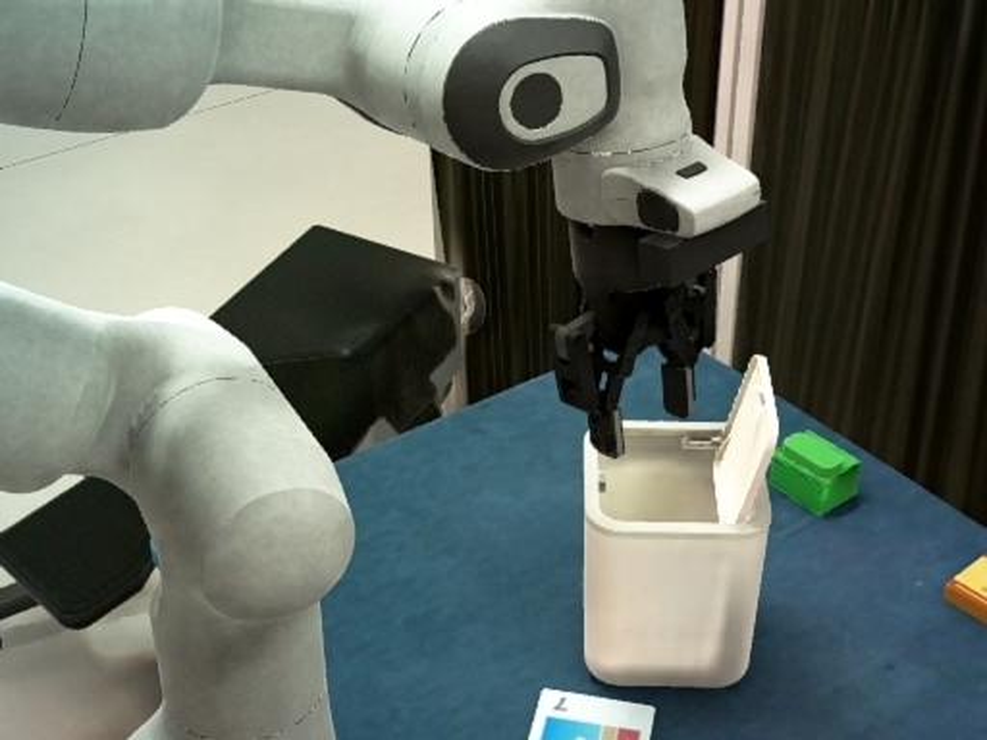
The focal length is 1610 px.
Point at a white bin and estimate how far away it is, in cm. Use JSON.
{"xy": [702, 490], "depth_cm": 133.0}
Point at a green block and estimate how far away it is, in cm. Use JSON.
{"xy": [822, 484], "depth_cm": 143.8}
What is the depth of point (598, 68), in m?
0.911
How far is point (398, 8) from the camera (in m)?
0.958
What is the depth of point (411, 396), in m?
1.954
